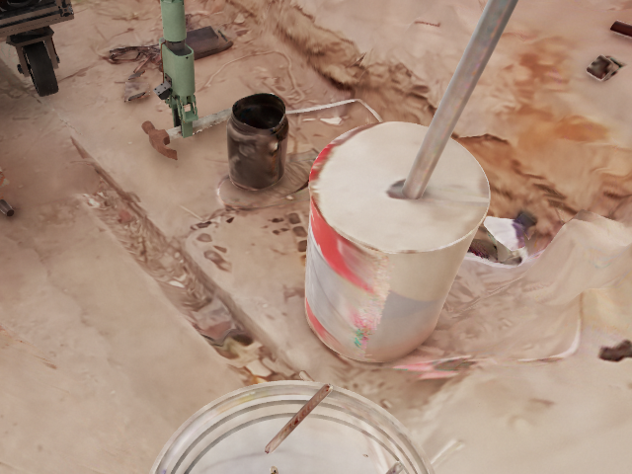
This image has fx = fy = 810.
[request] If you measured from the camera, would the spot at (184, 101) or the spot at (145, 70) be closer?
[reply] Of the spot at (184, 101) and the spot at (145, 70), the camera is closer to the spot at (184, 101).
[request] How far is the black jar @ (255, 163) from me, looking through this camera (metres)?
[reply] The distance from the camera to the black jar @ (255, 163) is 1.65 m.
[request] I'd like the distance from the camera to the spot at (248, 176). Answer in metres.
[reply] In camera coordinates, the spot at (248, 176) has a depth of 1.68 m.
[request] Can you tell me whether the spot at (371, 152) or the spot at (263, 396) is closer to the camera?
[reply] In the depth comparison of the spot at (371, 152) and the spot at (263, 396), the closer one is the spot at (263, 396).
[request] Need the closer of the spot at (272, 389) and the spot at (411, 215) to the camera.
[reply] Of the two, the spot at (272, 389) and the spot at (411, 215), the one nearest the camera is the spot at (272, 389).
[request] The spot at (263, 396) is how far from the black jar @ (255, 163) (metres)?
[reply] The distance separating the black jar @ (255, 163) and the spot at (263, 396) is roughly 0.74 m.
